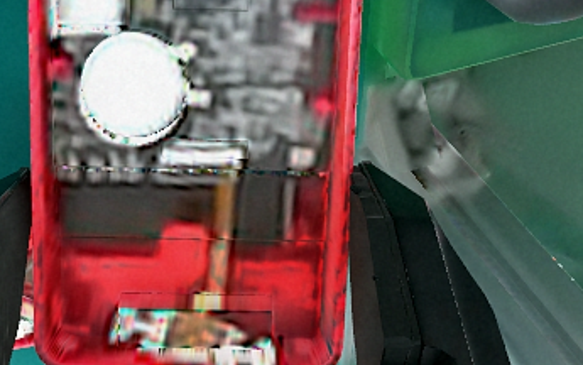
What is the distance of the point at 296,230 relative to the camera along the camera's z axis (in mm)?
153

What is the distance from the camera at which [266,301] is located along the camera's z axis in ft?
0.508

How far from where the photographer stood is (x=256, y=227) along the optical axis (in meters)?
0.152

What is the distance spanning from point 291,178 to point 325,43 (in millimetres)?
29

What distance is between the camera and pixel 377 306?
10.9 cm

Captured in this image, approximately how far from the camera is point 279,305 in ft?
0.520

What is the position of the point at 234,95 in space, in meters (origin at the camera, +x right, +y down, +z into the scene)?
(-0.011, -0.017, 0.141)

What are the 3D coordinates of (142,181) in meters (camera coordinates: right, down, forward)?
(-0.031, 0.000, 0.147)

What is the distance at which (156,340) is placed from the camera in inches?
5.91

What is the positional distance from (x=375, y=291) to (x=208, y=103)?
0.053 m

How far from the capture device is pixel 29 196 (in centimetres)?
14.2

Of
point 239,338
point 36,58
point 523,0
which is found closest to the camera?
point 36,58

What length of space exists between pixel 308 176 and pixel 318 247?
0.65 inches

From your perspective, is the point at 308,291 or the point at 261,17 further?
the point at 308,291

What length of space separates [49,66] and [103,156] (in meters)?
0.021

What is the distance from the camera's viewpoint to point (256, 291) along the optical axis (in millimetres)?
157

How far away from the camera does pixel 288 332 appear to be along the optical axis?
0.160m

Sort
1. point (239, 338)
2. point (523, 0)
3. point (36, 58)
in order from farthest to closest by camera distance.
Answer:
point (523, 0) → point (239, 338) → point (36, 58)

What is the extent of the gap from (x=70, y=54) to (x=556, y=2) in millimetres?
161

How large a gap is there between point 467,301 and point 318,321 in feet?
0.163

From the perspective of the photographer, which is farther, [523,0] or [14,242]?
[523,0]

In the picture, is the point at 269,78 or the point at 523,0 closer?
the point at 269,78

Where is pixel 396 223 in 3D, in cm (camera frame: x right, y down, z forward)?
(1.7, 0.7, 12.0)
